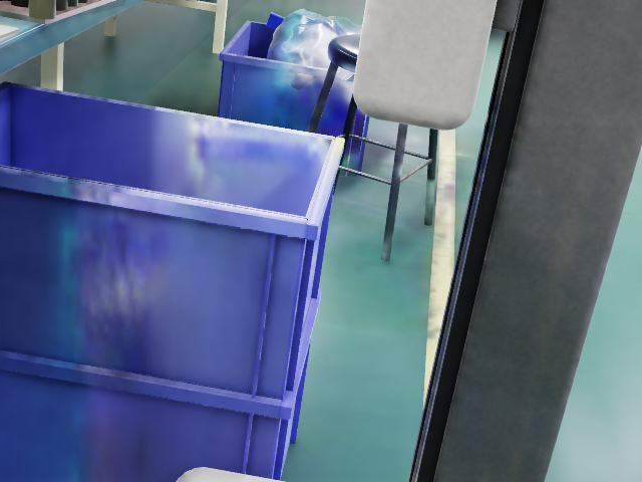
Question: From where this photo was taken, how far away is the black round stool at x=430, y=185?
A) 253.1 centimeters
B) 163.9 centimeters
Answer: A

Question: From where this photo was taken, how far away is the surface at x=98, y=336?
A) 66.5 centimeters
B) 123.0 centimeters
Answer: B

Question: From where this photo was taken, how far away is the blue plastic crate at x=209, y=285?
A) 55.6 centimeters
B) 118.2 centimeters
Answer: B

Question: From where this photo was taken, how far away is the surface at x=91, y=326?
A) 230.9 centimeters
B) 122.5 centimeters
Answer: B

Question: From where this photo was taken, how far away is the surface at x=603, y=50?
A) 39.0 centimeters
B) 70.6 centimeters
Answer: B

